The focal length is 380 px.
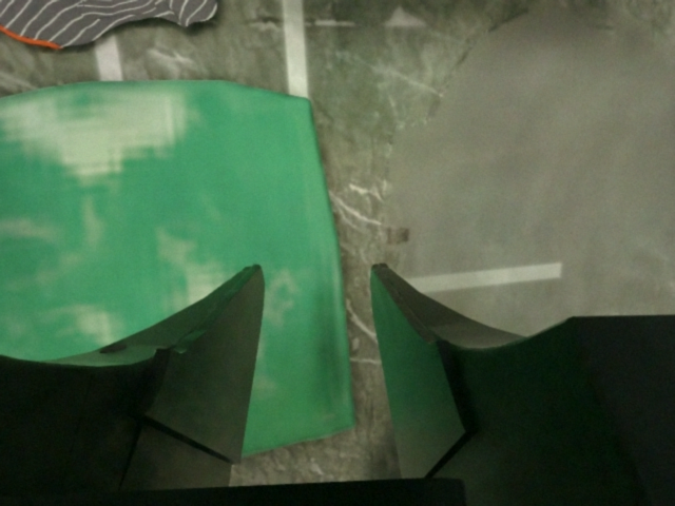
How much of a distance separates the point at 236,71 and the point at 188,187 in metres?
0.07

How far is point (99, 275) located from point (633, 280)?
0.37m

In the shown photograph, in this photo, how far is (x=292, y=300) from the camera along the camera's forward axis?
24.1 centimetres

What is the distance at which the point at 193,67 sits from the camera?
0.674 feet

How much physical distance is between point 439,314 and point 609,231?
0.26 metres

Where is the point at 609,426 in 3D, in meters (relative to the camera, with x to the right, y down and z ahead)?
(0.021, 0.013, 0.029)

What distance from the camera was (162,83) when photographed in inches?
7.80

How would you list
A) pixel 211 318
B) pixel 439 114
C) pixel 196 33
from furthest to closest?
pixel 439 114
pixel 196 33
pixel 211 318

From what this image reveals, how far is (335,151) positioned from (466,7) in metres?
0.11

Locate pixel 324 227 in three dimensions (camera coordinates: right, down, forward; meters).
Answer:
(-0.008, -0.016, 0.232)

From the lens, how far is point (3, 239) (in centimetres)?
20.4

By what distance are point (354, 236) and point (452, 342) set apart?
18.2cm

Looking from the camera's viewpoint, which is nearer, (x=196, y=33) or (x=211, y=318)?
(x=211, y=318)

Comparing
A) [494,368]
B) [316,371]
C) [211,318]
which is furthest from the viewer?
[316,371]

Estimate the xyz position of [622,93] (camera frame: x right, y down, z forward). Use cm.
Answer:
(18.9, -10.6, 25.2)

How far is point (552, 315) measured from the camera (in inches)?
11.35

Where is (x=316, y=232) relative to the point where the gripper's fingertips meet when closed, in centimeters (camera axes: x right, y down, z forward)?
(-0.4, -1.5, 9.2)

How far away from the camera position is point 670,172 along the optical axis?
27.4 cm

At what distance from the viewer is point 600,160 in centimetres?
26.2

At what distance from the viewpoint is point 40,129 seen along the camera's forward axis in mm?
194

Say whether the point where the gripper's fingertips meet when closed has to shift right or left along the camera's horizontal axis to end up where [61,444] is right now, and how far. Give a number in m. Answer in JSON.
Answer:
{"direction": "left", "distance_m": 0.022}

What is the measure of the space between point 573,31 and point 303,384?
284mm

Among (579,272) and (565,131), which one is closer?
(565,131)

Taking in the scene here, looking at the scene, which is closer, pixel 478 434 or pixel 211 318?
pixel 478 434

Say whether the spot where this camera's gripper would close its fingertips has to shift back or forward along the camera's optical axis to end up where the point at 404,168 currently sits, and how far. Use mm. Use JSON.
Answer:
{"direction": "forward", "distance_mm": 100}

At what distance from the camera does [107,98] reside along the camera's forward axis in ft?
0.64

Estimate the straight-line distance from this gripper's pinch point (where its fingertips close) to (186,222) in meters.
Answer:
0.11
